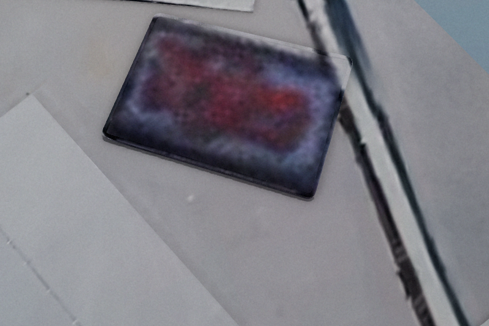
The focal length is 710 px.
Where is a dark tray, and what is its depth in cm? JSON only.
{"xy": [234, 84], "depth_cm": 85.3}
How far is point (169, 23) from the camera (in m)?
0.888
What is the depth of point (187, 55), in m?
0.869
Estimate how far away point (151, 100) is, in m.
0.846
